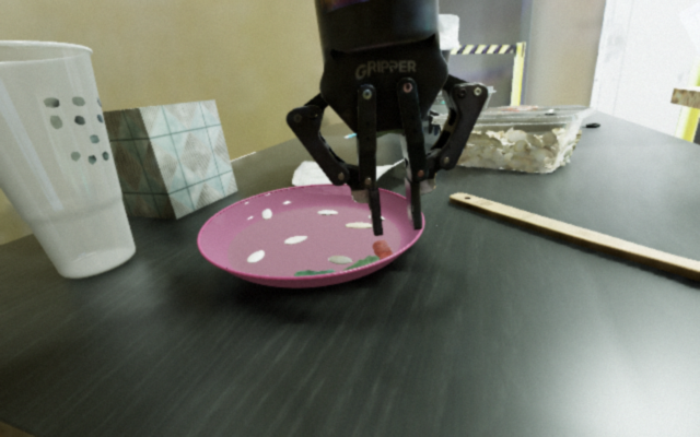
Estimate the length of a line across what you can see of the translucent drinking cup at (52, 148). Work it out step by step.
Real size: about 17.4 cm
Edges: (29, 40), (80, 277)
Size in pixels = sqrt((80 - 29)^2 + (277 - 40)^2) = 242 px
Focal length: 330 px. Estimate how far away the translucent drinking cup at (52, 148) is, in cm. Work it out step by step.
Distance from the camera = focal length * real size / size in pixels = 330 * 17.4 / 242 = 23.7 cm
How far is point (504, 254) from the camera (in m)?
0.244
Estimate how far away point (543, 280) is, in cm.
20.9
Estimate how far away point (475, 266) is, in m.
0.233
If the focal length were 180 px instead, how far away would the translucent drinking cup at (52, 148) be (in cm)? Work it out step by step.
Distance from the camera = focal length * real size / size in pixels = 180 * 17.4 / 242 = 12.9 cm
